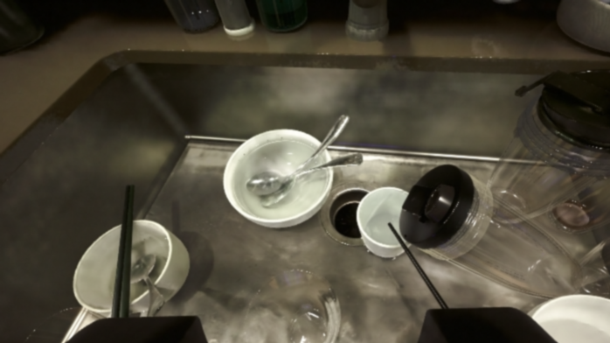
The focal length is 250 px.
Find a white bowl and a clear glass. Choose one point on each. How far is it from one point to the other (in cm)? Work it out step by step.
White bowl: pixel (287, 191), depth ≈ 38.0 cm
Clear glass: pixel (300, 306), depth ≈ 31.9 cm
Difference in the image plane ≈ 14.9 cm
Depth difference = 38.0 − 31.9 = 6.1 cm
Straight-line distance = √(difference in the image plane² + depth difference²) = √(14.9² + 6.1²) = 16.1 cm
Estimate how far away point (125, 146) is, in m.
0.39
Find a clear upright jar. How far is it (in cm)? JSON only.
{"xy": [543, 159], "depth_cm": 24.4}
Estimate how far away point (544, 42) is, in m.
0.30
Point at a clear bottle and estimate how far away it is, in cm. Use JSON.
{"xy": [508, 232], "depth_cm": 24.3}
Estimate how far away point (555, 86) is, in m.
0.23
